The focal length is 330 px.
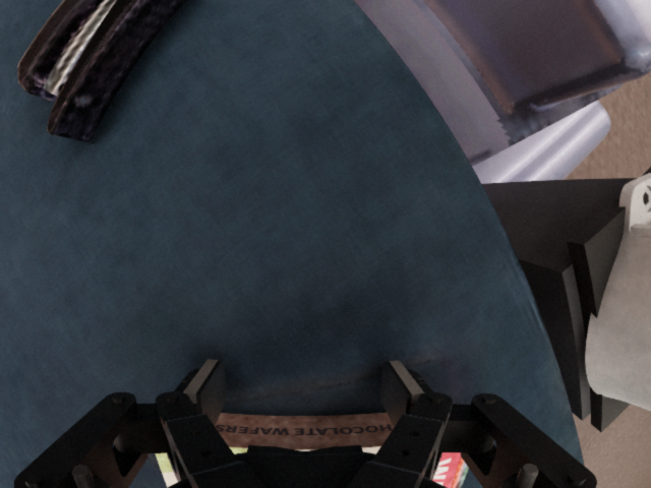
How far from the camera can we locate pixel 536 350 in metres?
0.154

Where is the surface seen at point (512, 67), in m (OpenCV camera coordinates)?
(0.171, -0.161, 0.234)

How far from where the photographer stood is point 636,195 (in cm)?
13.0

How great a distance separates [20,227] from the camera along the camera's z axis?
12.5 cm

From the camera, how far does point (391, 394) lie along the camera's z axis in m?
0.126

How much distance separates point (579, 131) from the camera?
19.07 inches

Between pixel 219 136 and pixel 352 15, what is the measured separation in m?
0.083

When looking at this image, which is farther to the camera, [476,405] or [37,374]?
[37,374]

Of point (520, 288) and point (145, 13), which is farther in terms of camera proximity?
point (520, 288)

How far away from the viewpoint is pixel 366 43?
0.416ft

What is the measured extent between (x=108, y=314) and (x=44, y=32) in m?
0.143

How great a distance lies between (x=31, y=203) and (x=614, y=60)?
369 millimetres

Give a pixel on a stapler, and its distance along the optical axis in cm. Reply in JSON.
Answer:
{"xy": [98, 51], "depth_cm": 9.1}

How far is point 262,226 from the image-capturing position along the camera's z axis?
0.135 m

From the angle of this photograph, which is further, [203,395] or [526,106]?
[526,106]

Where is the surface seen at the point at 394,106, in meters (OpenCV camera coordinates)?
(0.030, -0.060, 0.132)

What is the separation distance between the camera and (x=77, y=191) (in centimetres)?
12.6

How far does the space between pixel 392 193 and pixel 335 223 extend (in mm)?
28
